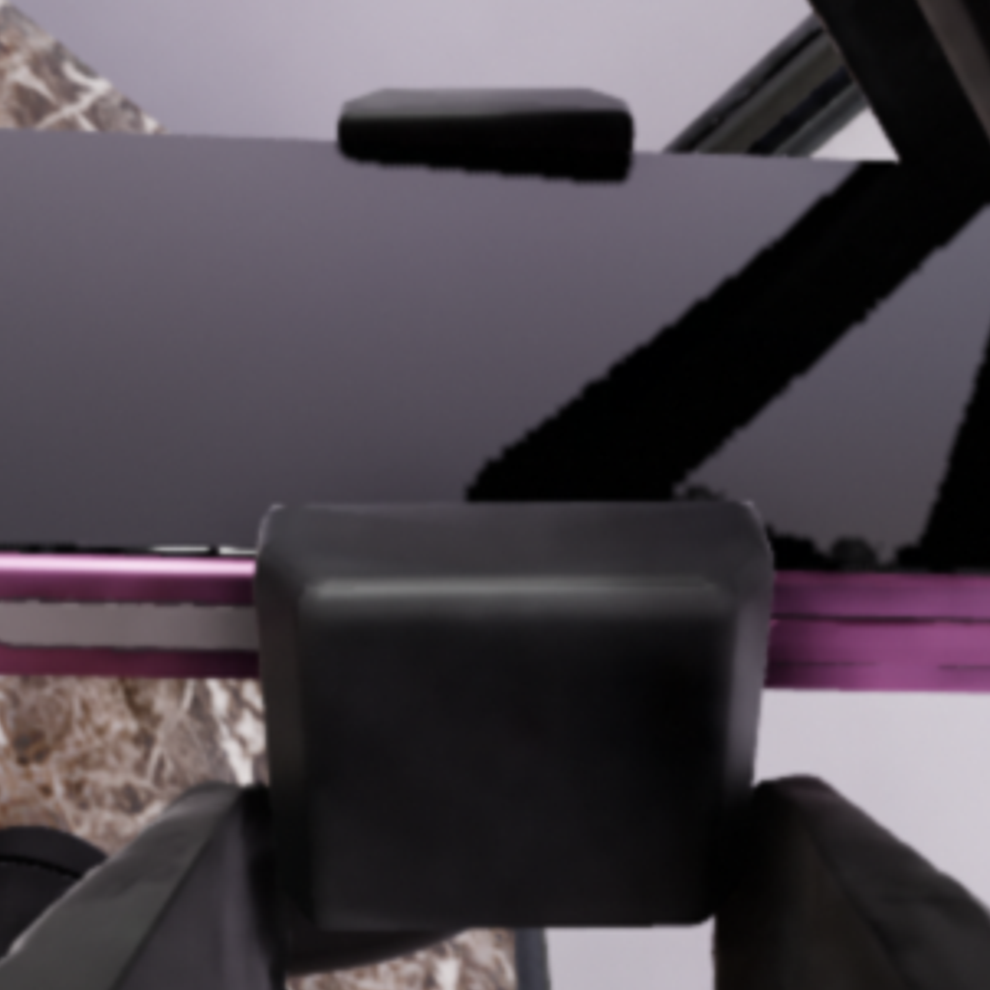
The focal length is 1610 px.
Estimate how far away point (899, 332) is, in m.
0.110
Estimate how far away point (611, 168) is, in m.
0.136
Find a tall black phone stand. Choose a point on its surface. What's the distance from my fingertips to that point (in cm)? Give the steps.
Where the fingertips would meet: at (503, 865), depth ~ 9.5 cm
Tall black phone stand: at (591, 732), depth ~ 8.0 cm
Ahead = object depth - fingertip depth = 8.0 - 9.5 = -1.5 cm
Right of the fingertips ~ 0.4 cm
Down from the fingertips ~ -0.8 cm
Distance = sqrt(ahead**2 + right**2 + down**2) = sqrt((-1.5)**2 + 0.4**2 + (-0.8)**2) = 1.7 cm
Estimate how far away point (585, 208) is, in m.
0.128
